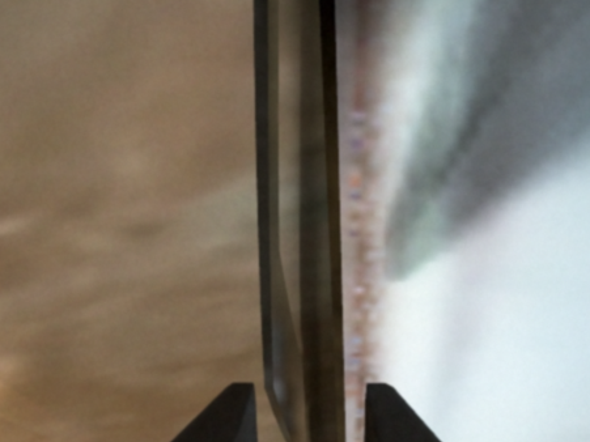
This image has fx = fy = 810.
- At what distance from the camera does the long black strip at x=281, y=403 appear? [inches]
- The range from the camera to the long black strip at x=281, y=403 is 4.8 inches.
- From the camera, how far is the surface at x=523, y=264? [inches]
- The camera sees the surface at x=523, y=264 at a depth of 4.2 inches.
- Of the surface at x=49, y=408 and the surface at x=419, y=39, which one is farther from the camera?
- In terms of distance to the camera, between the surface at x=419, y=39 and the surface at x=49, y=408 the larger belongs to the surface at x=49, y=408.
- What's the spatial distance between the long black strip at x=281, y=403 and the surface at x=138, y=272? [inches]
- A straight line from the long black strip at x=281, y=403 to the surface at x=138, y=272 would be 1.8 inches long.
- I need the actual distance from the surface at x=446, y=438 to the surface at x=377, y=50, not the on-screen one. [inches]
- A string stretched from the surface at x=446, y=438 to the surface at x=377, y=50 would measure 3.5 inches.
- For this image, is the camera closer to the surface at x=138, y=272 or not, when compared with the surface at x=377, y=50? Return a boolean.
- false
